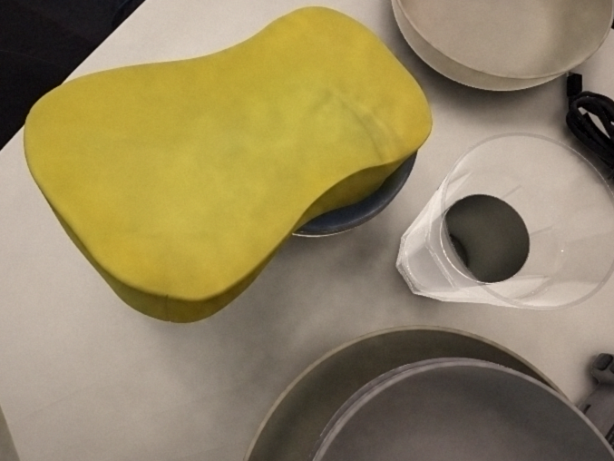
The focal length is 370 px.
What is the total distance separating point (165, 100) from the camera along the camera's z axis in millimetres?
181

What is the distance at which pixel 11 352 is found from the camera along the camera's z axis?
0.31m

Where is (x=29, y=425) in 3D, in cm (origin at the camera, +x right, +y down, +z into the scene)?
(-20.8, 14.7, 29.4)

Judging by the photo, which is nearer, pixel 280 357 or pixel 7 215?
pixel 280 357

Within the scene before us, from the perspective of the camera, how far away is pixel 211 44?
14.83 inches

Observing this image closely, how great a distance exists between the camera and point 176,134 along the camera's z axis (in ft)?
0.57

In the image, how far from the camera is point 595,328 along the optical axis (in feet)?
1.03

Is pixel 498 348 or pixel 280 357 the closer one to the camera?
pixel 498 348

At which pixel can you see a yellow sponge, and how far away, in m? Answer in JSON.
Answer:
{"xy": [277, 138], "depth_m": 0.191}

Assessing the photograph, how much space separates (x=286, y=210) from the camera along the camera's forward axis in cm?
18.0

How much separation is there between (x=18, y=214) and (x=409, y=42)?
387mm

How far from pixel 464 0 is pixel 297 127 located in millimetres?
324

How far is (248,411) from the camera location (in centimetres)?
29.7

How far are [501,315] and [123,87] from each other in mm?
322

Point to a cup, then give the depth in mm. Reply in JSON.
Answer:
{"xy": [559, 178], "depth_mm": 210}

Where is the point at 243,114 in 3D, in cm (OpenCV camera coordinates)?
(-3.2, -5.9, 19.0)

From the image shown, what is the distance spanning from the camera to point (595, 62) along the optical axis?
1.245 feet

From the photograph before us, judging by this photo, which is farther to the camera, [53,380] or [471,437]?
[53,380]

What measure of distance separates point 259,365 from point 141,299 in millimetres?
162
